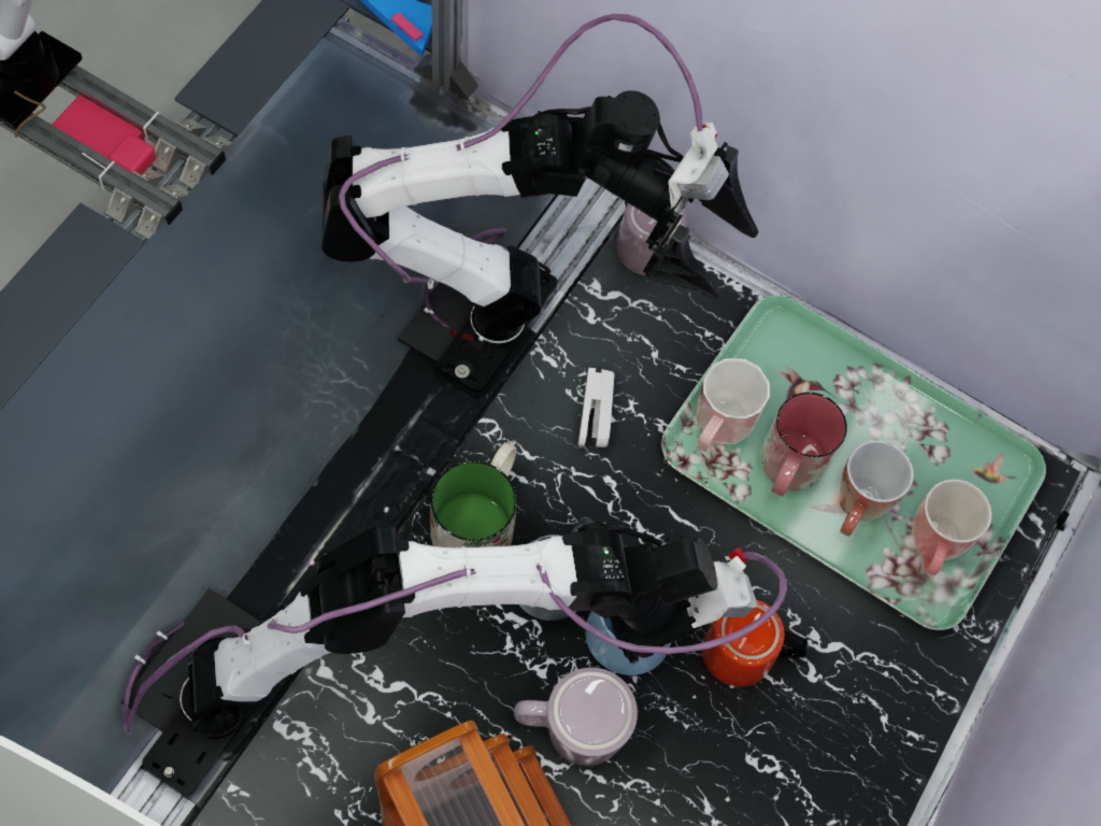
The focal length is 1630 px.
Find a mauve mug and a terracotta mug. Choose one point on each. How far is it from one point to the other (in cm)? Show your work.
Mauve mug: pixel (588, 712), depth ≈ 186.0 cm
Terracotta mug: pixel (890, 480), depth ≈ 204.3 cm
Gap across the image ≈ 46.2 cm
Depth gap = 204.3 - 186.0 = 18.3 cm
Distance = √(gap across the image² + depth gap²) = √(46.2² + 18.3²) = 49.7 cm
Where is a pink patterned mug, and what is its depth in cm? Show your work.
Location: (794, 467)
Edges: (776, 494), (825, 397)
Apparent size = √((825 - 776)² + (494 - 397)²) = 109 px
Physical size ≈ 13.7 cm
Distance = focal length × physical size / apparent size = 1630 × 13.7 / 109 = 204.9 cm
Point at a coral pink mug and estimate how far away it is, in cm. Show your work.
Location: (935, 524)
Edges: (915, 546), (983, 492)
Apparent size = √((983 - 915)² + (546 - 492)²) = 87 px
Physical size ≈ 11.0 cm
Distance = focal length × physical size / apparent size = 1630 × 11.0 / 87 = 206.1 cm
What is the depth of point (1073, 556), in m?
1.998
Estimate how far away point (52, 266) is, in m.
2.147
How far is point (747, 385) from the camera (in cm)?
206.5
